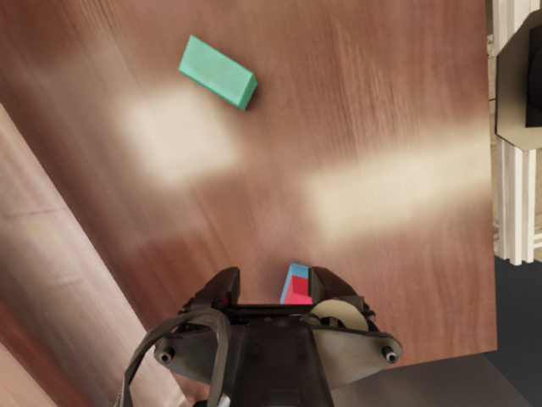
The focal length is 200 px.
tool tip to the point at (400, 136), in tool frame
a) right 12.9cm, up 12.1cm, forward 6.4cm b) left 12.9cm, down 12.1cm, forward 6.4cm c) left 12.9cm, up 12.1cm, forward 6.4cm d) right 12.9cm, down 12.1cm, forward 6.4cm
a

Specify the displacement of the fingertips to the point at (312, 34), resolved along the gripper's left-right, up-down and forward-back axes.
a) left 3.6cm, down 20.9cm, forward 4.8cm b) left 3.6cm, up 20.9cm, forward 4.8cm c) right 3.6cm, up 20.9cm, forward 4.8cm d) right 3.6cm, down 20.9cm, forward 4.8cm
c

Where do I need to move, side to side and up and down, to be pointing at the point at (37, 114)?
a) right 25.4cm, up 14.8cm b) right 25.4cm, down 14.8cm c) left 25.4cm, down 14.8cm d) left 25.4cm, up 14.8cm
d

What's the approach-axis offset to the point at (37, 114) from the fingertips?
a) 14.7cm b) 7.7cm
b

